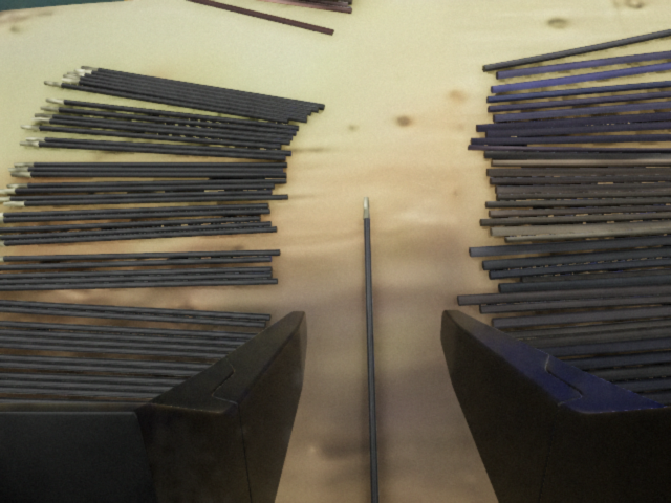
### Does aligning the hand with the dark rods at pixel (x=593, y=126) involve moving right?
Yep.

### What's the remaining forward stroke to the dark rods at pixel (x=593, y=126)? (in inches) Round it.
3 in.

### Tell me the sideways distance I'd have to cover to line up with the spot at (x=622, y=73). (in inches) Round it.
Right: 5 in.

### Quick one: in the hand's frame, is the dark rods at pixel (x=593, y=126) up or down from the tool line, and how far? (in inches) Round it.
Up: 2 in.

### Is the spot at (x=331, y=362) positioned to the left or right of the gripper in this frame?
Left.

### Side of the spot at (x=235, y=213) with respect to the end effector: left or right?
Left.

